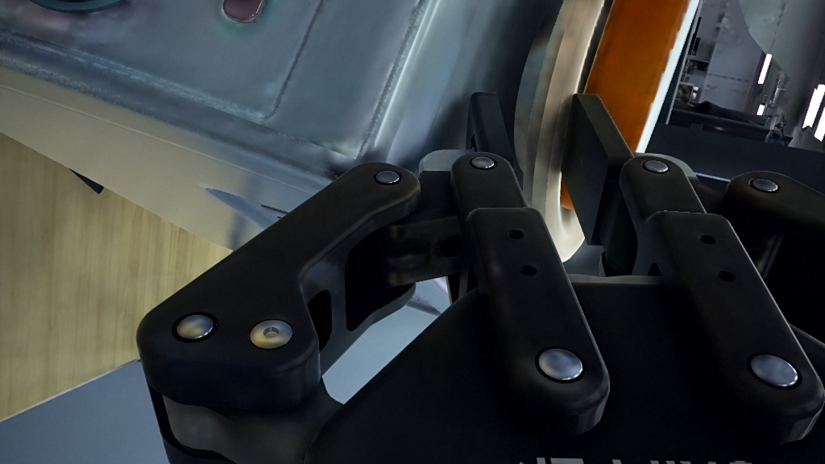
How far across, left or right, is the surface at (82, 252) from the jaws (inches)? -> Left by 8.8 in
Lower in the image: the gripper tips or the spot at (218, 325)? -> The spot at (218, 325)
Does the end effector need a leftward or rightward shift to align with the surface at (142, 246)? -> Left
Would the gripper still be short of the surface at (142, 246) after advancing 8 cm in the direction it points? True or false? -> True
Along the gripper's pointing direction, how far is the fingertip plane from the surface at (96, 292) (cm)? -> 16.1 cm
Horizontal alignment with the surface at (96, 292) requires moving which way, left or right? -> Left
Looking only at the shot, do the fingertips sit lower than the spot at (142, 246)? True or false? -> False
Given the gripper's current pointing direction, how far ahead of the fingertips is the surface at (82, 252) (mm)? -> 160 mm
